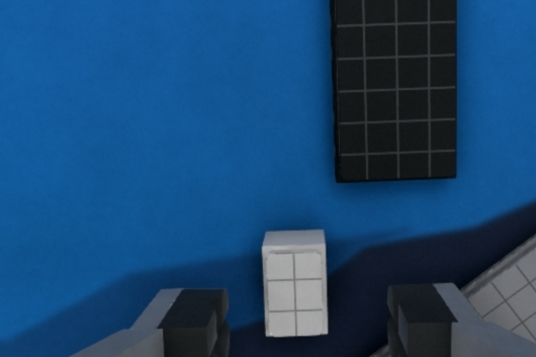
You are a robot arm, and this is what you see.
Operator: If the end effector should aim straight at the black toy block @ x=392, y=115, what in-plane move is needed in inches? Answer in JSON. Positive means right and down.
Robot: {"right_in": 0.8, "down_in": -1.8}
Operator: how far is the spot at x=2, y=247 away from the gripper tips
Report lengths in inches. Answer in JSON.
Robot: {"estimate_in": 3.3}
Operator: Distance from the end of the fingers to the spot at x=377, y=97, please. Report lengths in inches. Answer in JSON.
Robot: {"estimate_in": 2.2}
